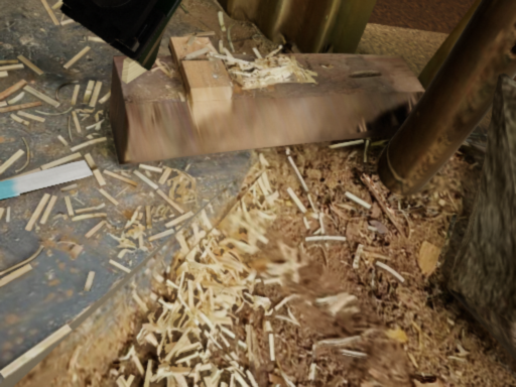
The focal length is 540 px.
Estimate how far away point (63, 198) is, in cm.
62.3
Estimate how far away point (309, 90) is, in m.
0.682
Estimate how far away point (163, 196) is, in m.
0.656
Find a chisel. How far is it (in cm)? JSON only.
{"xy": [16, 183], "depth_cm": 60.8}
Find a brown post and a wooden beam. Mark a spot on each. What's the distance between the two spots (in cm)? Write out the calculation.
Brown post: at (491, 47), depth ~ 54.4 cm
Wooden beam: at (180, 111), depth ~ 62.0 cm
Difference across the image ~ 32.5 cm
Depth difference = 62.0 - 54.4 = 7.6 cm
Straight-line distance = sqrt(difference across the image**2 + depth difference**2) = sqrt(32.5**2 + 7.6**2) = 33.4 cm
